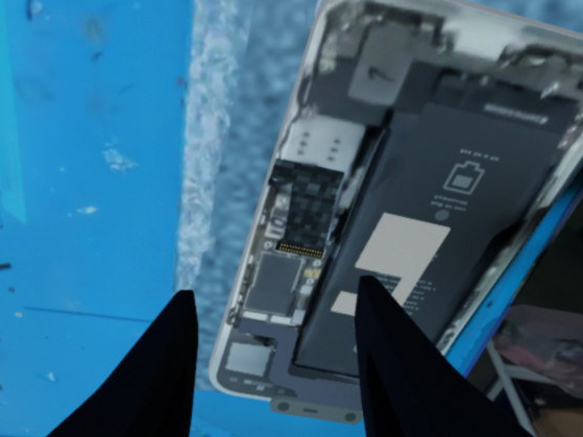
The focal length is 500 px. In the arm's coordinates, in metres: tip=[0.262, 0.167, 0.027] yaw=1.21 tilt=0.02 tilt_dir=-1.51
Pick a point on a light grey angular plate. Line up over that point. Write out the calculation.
Light grey angular plate: pixel (414, 245)
Where the gripper would land: (278, 218)
Offset right in the picture: about 0.036 m
Offset up in the picture: about -0.007 m
Picture right, in the arm's axes = (cos(yaw), sin(yaw)) = (cos(1.21), sin(1.21)) = (0.353, 0.936)
Picture up, in the arm's axes = (-sin(yaw), cos(yaw)) = (-0.936, 0.353)
Move = offset right * picture right + offset up * picture up = 0.036 * (0.353, 0.936) + (-0.007) * (-0.936, 0.353) = (0.019, 0.031) m
New position = tip + move = (0.262, 0.167) + (0.019, 0.031) = (0.281, 0.198) m
Length of the move = sqrt(0.019^2 + 0.031^2) = 0.036 m
Lined up to begin with (within 0.02 m)? 0.036 >= 0.02, so no
